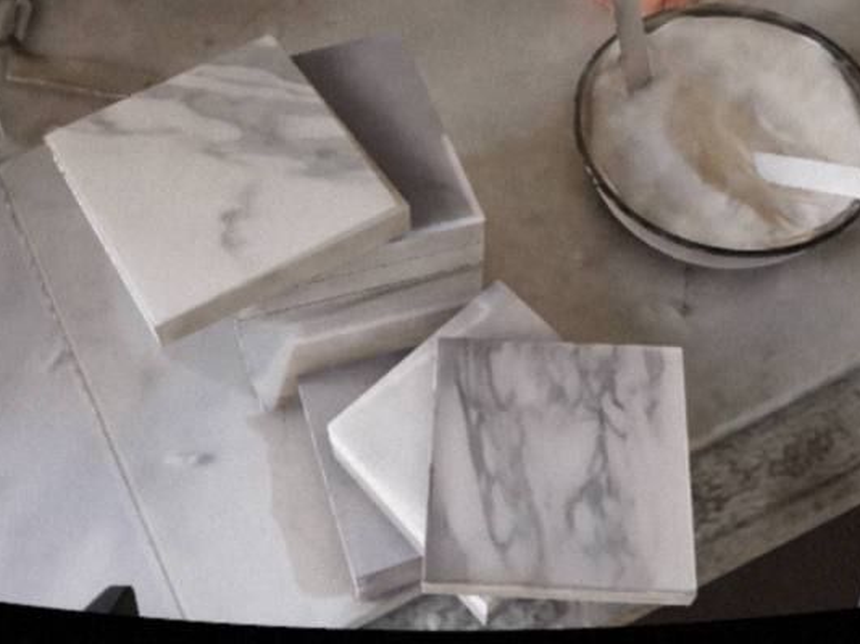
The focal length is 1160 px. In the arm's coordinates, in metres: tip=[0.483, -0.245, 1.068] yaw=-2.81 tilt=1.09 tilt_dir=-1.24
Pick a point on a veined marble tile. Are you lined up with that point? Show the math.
Veined marble tile: at (554, 452)
Going straight down, the gripper lands: below the picture
Offset right in the picture ≈ 0.033 m
Offset up in the picture ≈ 0.136 m
Picture right, in the arm's axes = (cos(yaw), sin(yaw)) = (cos(-2.81), sin(-2.81)) = (-0.946, -0.326)
Picture up, in the arm's axes = (-sin(yaw), cos(yaw)) = (0.326, -0.946)
Move = offset right × picture right + offset up × picture up = 0.033 × (-0.946, -0.326) + 0.136 × (0.326, -0.946) = (0.013, -0.139) m
Goal = tip + move = (0.483, -0.245) + (0.013, -0.139) = (0.496, -0.384) m
Distance to move = √(0.013² + (-0.139)²) = 0.140 m
Lined up (within 0.02 m)? 0.140 ≥ 0.02, so no
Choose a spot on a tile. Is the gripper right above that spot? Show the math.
Tile: at (475, 254)
Going straight down, the gripper lands: below the picture
Offset right in the picture ≈ 0.004 m
Offset up in the picture ≈ 0.213 m
Picture right, in the arm's axes = (cos(yaw), sin(yaw)) = (cos(-2.81), sin(-2.81)) = (-0.946, -0.326)
Picture up, in the arm's axes = (-sin(yaw), cos(yaw)) = (0.326, -0.946)
Move = offset right × picture right + offset up × picture up = 0.004 × (-0.946, -0.326) + 0.213 × (0.326, -0.946) = (0.066, -0.203) m
Goal = tip + move = (0.483, -0.245) + (0.066, -0.203) = (0.549, -0.448) m
Distance to move = √(0.066² + (-0.203)²) = 0.213 m
Lined up (within 0.02 m)? 0.213 ≥ 0.02, so no
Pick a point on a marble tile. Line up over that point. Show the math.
Marble tile: at (257, 207)
Going straight down, the gripper lands: below the picture
Offset right in the picture ≈ -0.078 m
Offset up in the picture ≈ 0.210 m
Picture right, in the arm's axes = (cos(yaw), sin(yaw)) = (cos(-2.81), sin(-2.81)) = (-0.946, -0.326)
Picture up, in the arm's axes = (-sin(yaw), cos(yaw)) = (0.326, -0.946)
Move = offset right × picture right + offset up × picture up = -0.078 × (-0.946, -0.326) + 0.210 × (0.326, -0.946) = (0.142, -0.173) m
Goal = tip + move = (0.483, -0.245) + (0.142, -0.173) = (0.625, -0.418) m
Distance to move = √(0.142² + (-0.173)²) = 0.224 m
Lined up to begin with (within 0.02 m)? 0.224 ≥ 0.02, so no
